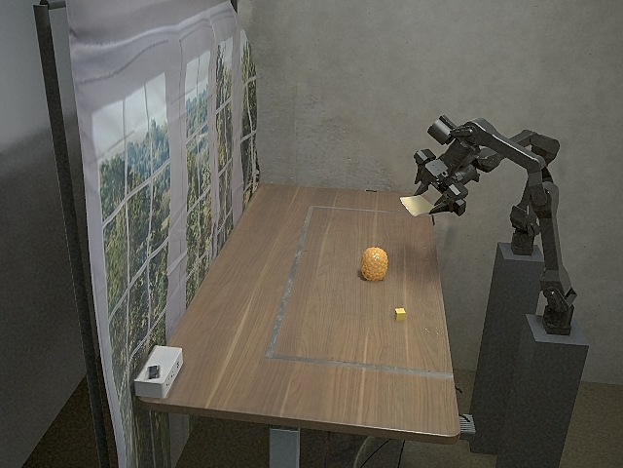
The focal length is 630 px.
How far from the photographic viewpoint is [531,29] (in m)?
2.383

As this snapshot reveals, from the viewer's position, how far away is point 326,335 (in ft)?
5.541

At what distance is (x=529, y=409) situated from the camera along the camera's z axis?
1790 millimetres

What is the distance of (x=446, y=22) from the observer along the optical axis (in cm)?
241.1

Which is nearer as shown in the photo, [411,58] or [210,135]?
[210,135]

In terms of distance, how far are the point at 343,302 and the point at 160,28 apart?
918mm

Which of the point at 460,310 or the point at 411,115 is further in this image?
the point at 460,310

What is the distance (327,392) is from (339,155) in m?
1.393

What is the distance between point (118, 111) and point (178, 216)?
0.515 metres

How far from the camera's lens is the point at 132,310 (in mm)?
1380

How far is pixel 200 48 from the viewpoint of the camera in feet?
5.378

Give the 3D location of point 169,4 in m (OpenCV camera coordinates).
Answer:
(-0.315, -0.510, 1.395)

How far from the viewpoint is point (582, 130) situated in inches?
98.62

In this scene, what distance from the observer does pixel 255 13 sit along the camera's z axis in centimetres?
248.5

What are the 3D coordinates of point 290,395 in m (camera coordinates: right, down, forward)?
(-0.049, 0.375, 1.460)

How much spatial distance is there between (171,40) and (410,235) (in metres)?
1.203

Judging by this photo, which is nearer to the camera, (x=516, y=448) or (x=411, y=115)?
(x=516, y=448)

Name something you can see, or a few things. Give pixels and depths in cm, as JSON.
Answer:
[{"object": "white box", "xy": [151, 377], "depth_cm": 143.2}, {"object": "bumpy orange ball", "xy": [377, 266], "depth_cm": 194.0}]
